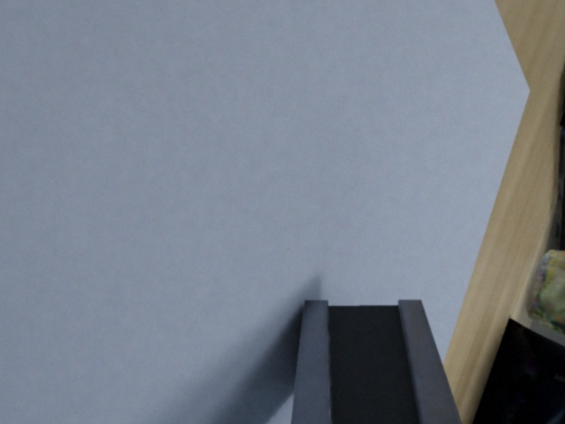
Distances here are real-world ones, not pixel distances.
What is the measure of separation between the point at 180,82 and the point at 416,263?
0.121m

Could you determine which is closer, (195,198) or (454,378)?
(195,198)

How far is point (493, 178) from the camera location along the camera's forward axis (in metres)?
0.236

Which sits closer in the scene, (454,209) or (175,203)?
(175,203)

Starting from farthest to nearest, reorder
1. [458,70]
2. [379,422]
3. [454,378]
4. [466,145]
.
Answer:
[454,378] → [466,145] → [458,70] → [379,422]

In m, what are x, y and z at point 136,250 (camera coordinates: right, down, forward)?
(-0.017, 0.005, 0.076)

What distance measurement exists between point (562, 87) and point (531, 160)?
53mm

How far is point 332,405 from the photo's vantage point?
3.96 inches

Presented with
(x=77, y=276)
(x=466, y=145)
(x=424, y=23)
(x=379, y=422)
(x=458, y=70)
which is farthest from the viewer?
(x=466, y=145)

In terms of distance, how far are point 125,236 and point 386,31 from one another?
0.068m

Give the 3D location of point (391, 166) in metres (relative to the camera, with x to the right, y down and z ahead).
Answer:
(0.025, -0.010, 0.140)

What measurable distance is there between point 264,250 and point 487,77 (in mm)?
117

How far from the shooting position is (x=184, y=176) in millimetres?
79

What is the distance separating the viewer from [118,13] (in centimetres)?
6.3

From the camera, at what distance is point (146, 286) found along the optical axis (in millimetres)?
79

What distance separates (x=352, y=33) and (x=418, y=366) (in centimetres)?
5.7

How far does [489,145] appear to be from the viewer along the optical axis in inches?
8.48

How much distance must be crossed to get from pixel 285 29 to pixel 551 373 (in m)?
0.373

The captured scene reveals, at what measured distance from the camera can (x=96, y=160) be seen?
0.217ft

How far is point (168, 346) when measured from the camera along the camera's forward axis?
0.087 meters

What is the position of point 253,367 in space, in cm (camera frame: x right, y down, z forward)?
(-0.5, 2.7, 11.1)

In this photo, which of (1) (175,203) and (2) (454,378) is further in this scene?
(2) (454,378)

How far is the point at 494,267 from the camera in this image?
30.8 cm
